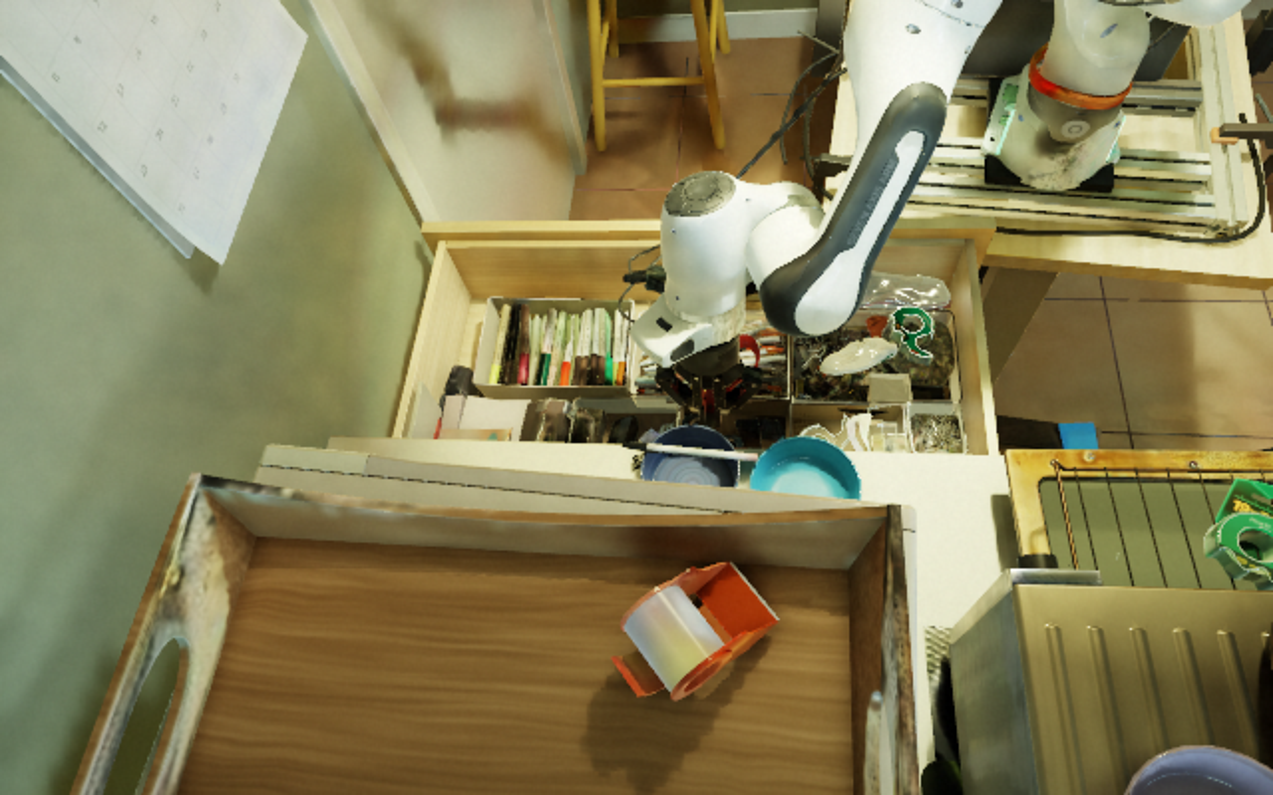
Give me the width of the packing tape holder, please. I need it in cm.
7
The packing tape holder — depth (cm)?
52
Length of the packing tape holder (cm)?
11
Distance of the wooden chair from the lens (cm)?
213
